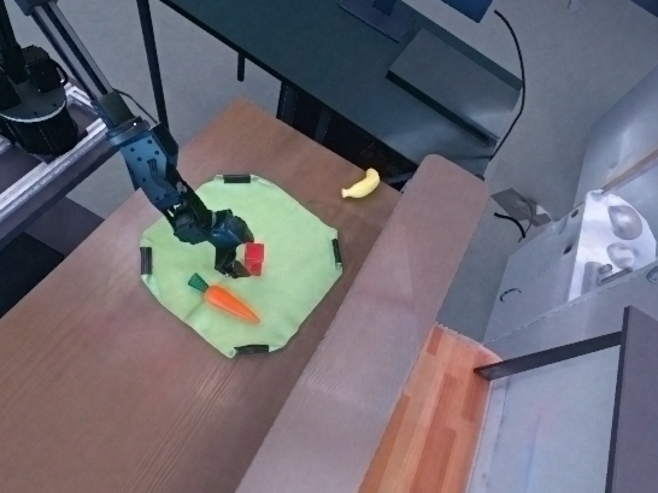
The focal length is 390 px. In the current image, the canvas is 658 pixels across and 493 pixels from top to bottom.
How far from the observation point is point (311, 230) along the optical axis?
0.719 metres

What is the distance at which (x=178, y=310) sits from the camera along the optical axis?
590 millimetres

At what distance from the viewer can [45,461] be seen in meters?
0.463

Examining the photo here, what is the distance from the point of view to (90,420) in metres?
0.495

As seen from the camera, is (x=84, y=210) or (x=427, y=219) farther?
(x=84, y=210)

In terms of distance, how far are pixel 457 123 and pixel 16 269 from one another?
43.41 inches

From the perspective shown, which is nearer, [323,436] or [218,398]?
[323,436]

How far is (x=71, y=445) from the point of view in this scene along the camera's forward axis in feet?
1.563

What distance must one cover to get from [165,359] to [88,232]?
2.784ft

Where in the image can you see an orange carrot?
(217, 293)

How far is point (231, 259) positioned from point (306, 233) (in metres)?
0.193

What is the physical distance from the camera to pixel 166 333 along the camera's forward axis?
0.571 meters

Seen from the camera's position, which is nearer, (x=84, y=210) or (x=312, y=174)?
(x=312, y=174)

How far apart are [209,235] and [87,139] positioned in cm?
35.7

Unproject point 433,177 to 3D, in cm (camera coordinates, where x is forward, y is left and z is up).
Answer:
(68.2, -18.2, 11.7)

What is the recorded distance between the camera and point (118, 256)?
2.009 feet

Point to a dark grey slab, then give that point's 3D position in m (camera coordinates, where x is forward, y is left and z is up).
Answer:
[458,81], at (1.161, -0.376, 0.471)

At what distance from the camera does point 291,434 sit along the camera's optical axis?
16.74 inches

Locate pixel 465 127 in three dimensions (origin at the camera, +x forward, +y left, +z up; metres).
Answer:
(1.102, -0.381, 0.326)
